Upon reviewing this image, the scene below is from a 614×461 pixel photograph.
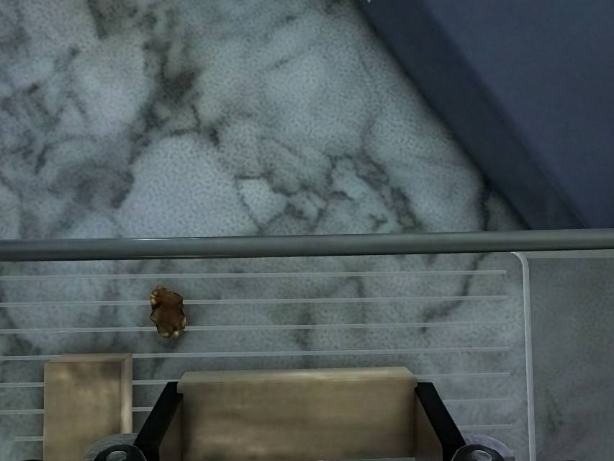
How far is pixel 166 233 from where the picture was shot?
18.7cm

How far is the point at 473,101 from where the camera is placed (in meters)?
0.17

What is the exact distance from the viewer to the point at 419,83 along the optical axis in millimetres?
189

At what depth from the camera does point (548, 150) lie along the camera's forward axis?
0.16m

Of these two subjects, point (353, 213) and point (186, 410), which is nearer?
point (186, 410)

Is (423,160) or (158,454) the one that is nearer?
(158,454)

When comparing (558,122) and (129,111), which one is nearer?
(558,122)

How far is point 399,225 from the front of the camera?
19.2 centimetres

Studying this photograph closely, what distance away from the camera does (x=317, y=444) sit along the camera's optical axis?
0.511ft

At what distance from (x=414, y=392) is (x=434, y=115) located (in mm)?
103

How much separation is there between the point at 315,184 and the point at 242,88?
0.150 ft

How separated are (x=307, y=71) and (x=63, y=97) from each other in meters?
0.09

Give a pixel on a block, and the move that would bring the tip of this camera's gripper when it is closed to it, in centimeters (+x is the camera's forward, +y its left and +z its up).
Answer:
[245,415], offset (-1.9, 1.6, 0.0)

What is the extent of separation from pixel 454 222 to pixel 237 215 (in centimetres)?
8.3

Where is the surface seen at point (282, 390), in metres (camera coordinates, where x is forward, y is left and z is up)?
(0.155, 0.008, -0.050)

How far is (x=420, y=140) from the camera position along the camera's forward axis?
193 mm

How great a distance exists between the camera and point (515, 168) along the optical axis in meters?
0.17

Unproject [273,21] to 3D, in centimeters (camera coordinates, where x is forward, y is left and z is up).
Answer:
(19.2, 1.3, 8.0)
